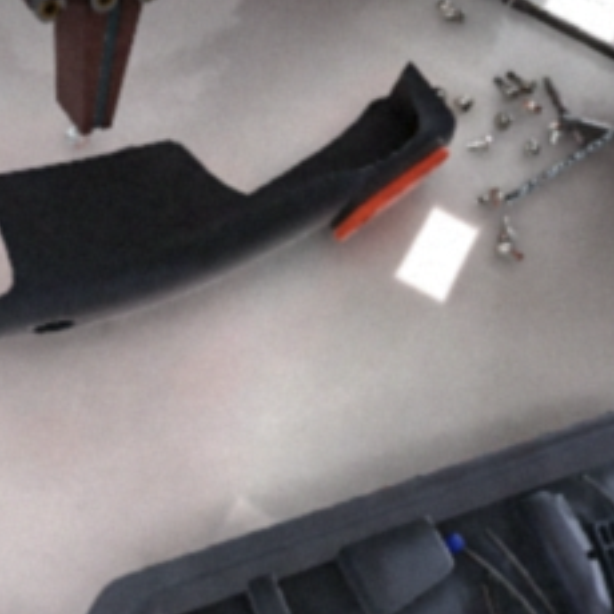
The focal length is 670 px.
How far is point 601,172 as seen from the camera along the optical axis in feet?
1.532

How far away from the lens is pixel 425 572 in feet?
0.897

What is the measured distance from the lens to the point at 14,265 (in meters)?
0.260

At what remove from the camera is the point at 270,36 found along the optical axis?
1.552ft

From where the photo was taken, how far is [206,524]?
286 millimetres

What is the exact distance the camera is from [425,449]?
328 millimetres

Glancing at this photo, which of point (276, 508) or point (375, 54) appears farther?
point (375, 54)

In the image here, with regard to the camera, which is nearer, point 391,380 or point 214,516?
point 214,516

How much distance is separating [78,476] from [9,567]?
0.044 meters

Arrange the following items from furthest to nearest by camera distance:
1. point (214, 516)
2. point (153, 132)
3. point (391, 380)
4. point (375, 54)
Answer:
point (375, 54) → point (153, 132) → point (391, 380) → point (214, 516)

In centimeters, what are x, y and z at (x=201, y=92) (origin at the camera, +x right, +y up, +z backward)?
(-6.9, 13.7, -42.9)

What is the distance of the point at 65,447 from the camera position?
0.291 metres

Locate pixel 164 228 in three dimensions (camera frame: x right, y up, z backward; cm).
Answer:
(-6.3, 3.4, -28.9)

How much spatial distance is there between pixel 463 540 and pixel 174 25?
372mm

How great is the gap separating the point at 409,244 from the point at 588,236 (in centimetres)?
12.2

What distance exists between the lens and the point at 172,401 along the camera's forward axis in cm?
31.3

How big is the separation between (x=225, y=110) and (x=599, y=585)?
1.083ft
